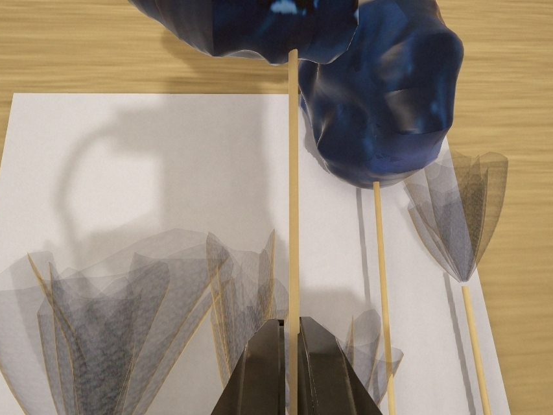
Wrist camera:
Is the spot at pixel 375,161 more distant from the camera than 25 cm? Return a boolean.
False
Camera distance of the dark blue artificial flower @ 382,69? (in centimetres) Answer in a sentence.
Measured from the camera, the dark blue artificial flower @ 382,69 is 13.2 cm away.
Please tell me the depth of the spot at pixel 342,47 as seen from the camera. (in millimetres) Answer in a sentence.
The spot at pixel 342,47 appears at a camera distance of 109 mm.
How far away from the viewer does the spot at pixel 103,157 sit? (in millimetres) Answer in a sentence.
In camera coordinates, the spot at pixel 103,157 has a depth of 182 mm.
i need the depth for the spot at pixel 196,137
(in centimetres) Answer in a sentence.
Relative to the camera, the spot at pixel 196,137 sits at a depth of 19.0 cm.
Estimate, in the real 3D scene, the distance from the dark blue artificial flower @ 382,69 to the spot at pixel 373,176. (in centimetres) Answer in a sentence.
The 3D distance between the dark blue artificial flower @ 382,69 and the spot at pixel 373,176 comes to 4.5 cm.
